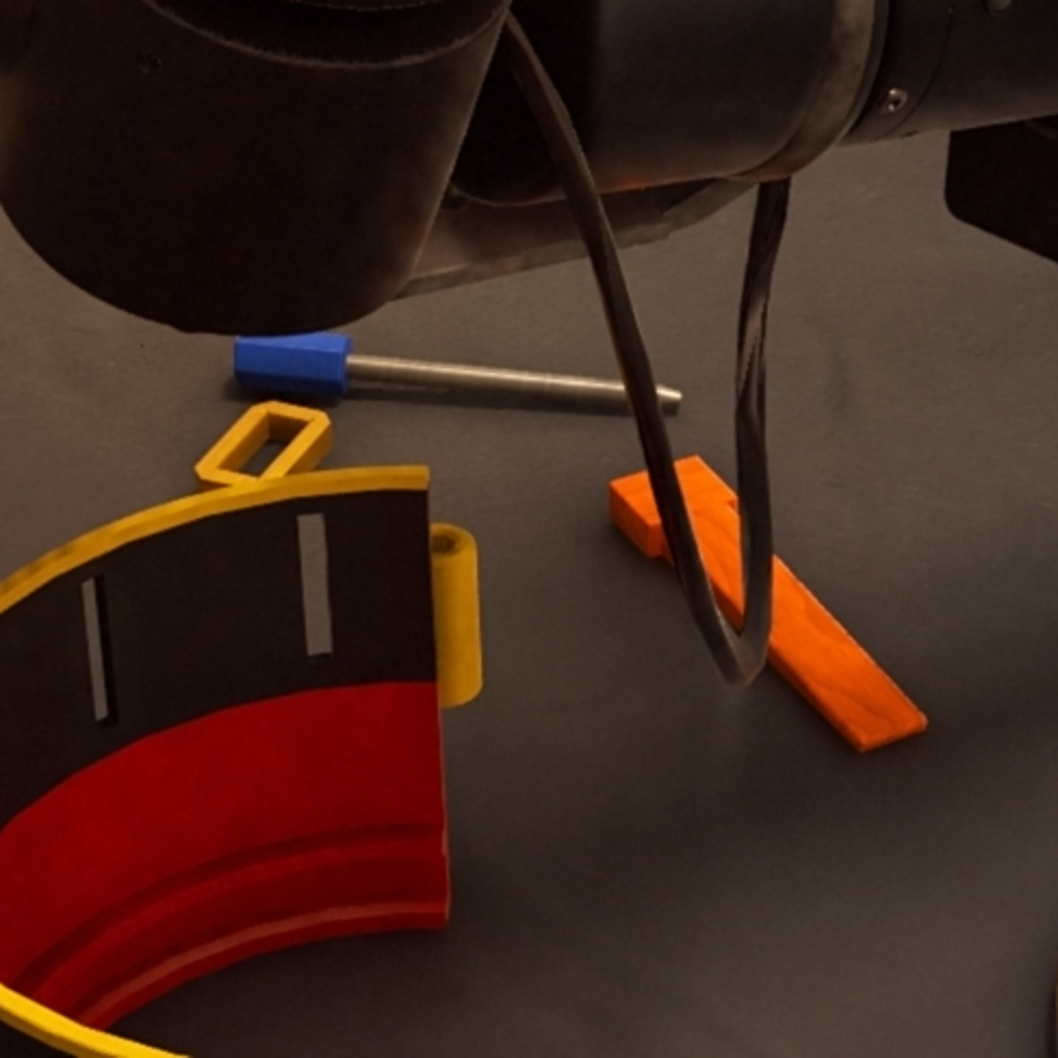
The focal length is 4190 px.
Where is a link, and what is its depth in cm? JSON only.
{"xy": [306, 426], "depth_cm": 80.6}
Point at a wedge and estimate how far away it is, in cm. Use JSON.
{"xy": [844, 666], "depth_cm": 73.7}
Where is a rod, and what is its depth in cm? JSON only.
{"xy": [313, 360], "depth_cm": 81.9}
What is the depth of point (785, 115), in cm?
58.6
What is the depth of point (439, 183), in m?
0.560
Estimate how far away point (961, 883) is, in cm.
69.3
